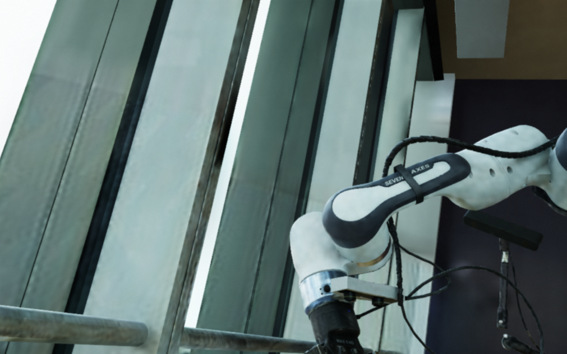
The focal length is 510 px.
distance camera the point at (359,102)
1. 106.5 cm
2. 196.2 cm
3. 361.4 cm
4. 57.8 cm
2
What's the depth to the point at (189,99)?
1. 275.1 cm
2. 93.2 cm
3. 54.3 cm
4. 160.1 cm
2
Kindly provide the distance between the point at (192,119) and the point at (365,256).
1. 68.1 cm
2. 120.0 cm
3. 38.6 cm
3
How far does the point at (365,256) lie from the point of view of this shot?
1. 247.9 cm
2. 85.6 cm
3. 145.6 cm
4. 422.1 cm
2
